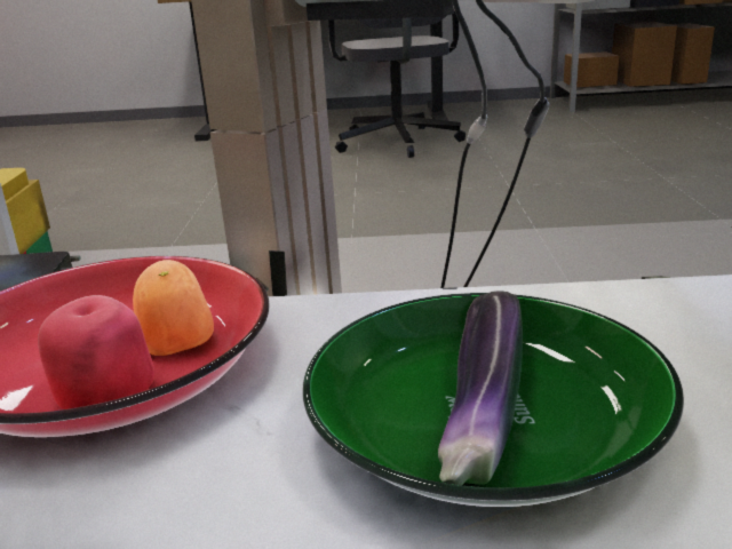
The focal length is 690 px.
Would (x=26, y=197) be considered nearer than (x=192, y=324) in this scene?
No

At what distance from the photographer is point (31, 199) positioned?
6.389 ft

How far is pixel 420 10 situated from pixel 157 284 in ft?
1.29

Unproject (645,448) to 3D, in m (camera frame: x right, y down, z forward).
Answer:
(0.140, 0.088, 0.349)

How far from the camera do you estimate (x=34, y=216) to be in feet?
6.44

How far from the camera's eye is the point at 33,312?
1.907ft

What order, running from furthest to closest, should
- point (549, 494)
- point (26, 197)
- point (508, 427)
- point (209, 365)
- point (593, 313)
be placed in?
point (26, 197) → point (593, 313) → point (209, 365) → point (508, 427) → point (549, 494)

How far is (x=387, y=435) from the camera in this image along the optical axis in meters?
0.42

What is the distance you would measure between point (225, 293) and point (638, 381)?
33.0 cm

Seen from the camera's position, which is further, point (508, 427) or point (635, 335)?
point (635, 335)

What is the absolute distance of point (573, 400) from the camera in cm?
44.3

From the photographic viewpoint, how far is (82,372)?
43.1cm

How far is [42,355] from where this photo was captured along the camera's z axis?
1.427 ft

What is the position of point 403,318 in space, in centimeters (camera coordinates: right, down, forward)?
(2.8, 3.3, 51.5)

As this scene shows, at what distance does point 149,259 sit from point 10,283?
654mm

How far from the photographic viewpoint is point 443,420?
431mm
